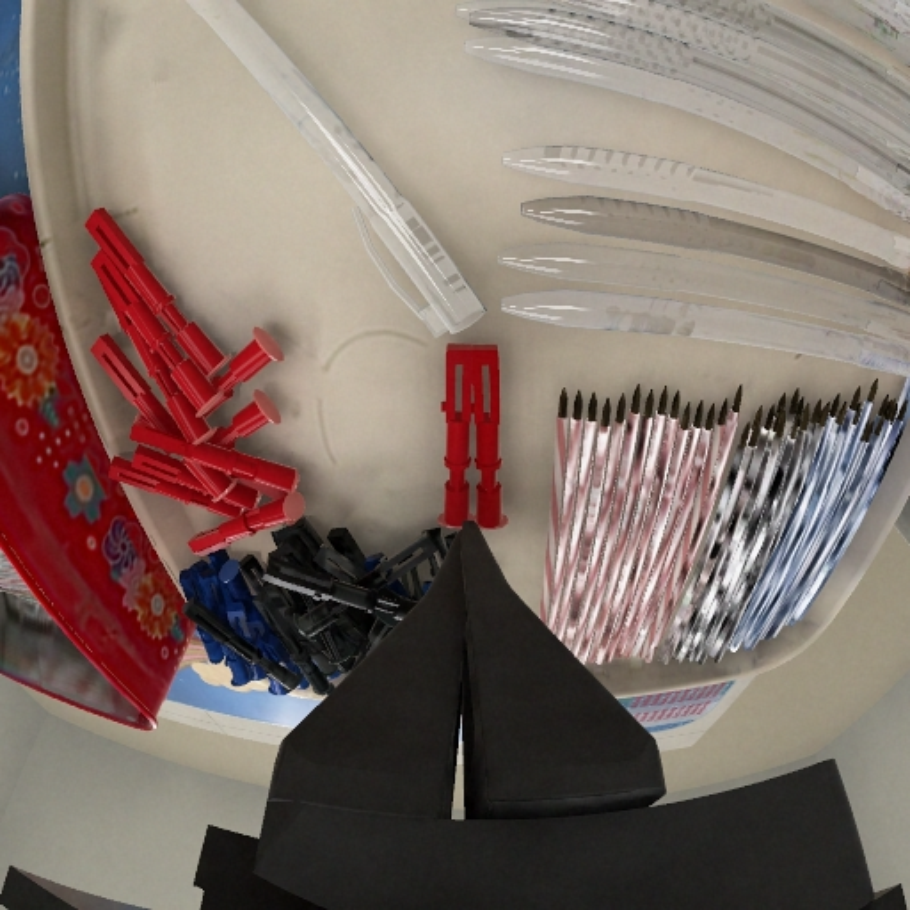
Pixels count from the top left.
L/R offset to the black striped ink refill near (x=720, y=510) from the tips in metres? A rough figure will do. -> I'd say 0.08 m to the right.
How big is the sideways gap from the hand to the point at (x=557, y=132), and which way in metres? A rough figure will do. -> 0.02 m to the right to line up with the point at (x=557, y=132).
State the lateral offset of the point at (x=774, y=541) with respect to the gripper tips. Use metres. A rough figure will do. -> 0.11 m to the right.
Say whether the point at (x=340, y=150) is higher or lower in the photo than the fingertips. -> In the photo, the point at (x=340, y=150) appears higher than the fingertips.
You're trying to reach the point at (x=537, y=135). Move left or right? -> For the point at (x=537, y=135), it's right.
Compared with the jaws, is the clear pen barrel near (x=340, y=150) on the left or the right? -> Left, I think.
